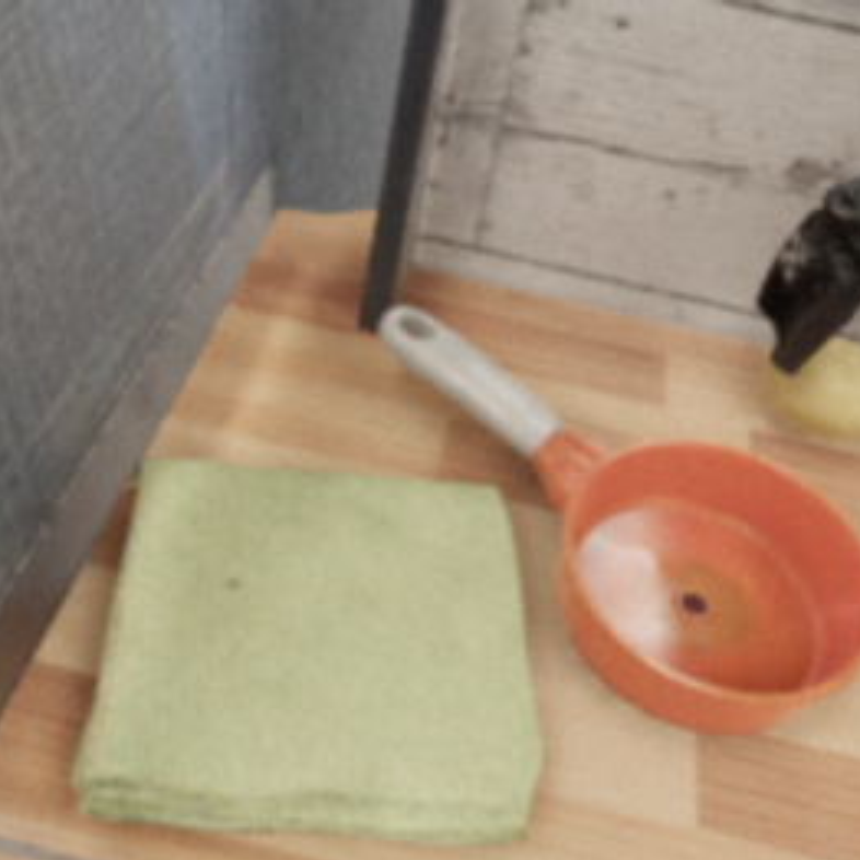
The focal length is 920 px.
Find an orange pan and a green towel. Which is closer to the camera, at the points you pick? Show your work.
Orange pan: at (782, 602), depth ≈ 27.0 cm
Green towel: at (326, 622), depth ≈ 23.4 cm
Depths: 23.4 < 27.0
Closer: green towel
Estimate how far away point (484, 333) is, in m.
0.339
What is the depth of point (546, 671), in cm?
24.9
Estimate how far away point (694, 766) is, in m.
0.236
